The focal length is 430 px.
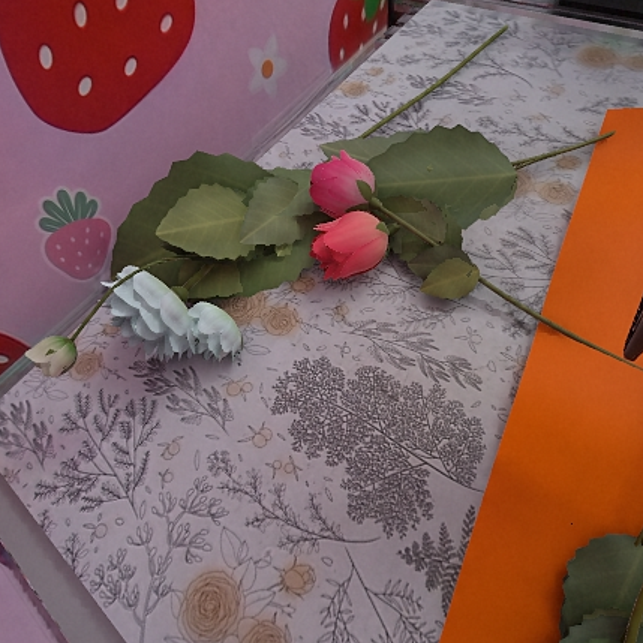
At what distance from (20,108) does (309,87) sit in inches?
13.44

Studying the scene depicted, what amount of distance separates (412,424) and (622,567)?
0.136m

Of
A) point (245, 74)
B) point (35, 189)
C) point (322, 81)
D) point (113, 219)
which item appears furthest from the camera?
point (322, 81)

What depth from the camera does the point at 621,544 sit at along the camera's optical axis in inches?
8.96

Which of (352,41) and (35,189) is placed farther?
(352,41)

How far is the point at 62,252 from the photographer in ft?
1.400

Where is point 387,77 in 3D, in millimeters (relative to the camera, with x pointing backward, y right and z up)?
(-504, 77, 280)

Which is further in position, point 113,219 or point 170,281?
point 113,219

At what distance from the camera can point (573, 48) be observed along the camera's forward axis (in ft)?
1.537

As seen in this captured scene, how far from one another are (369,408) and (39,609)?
0.888ft

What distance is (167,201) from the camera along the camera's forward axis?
1.272ft

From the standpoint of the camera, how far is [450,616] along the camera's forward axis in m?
0.233

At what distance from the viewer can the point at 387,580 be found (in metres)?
0.250

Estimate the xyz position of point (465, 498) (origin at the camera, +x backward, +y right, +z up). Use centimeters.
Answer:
(-26.4, 9.1, -11.1)

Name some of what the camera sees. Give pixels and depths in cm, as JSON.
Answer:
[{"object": "blue fake flower", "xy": [621, 639], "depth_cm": 19.6}, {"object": "white fake flower", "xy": [251, 240], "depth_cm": 35.8}]

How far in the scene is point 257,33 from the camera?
0.474 m

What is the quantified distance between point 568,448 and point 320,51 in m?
0.536

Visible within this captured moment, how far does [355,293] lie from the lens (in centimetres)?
35.9
